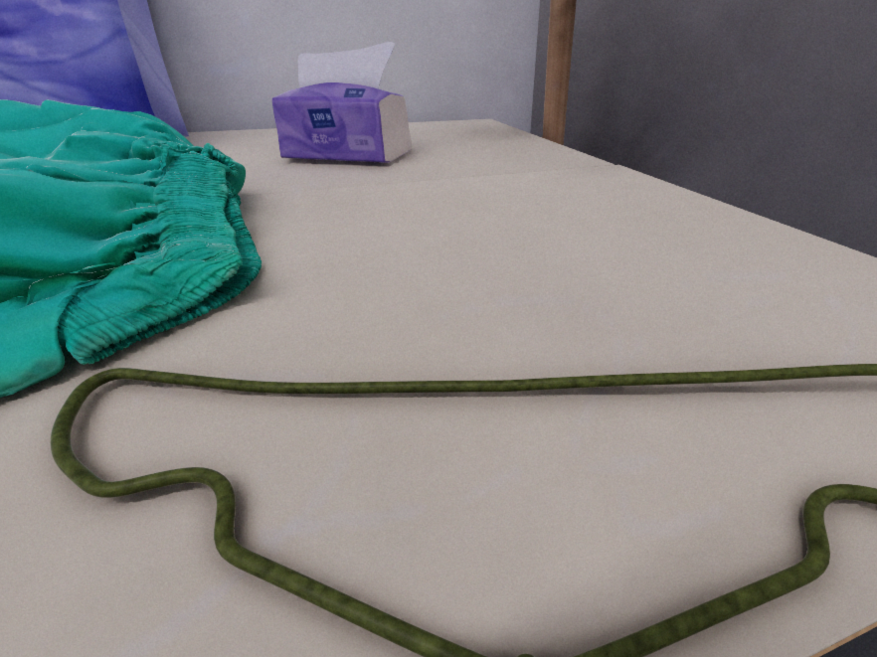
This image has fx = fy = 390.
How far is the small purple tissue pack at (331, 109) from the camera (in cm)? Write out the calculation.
Real size ≈ 13.8 cm
Endpoints: (274, 117), (404, 100)
Size in the image = √((404 - 274)² + (117 - 100)²) = 131 px
Depth = focal length · real size / size in the image = 390 · 13.8 / 131 = 41.1 cm
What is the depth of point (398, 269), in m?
0.218
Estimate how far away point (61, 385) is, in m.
0.142
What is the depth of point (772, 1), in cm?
53.5
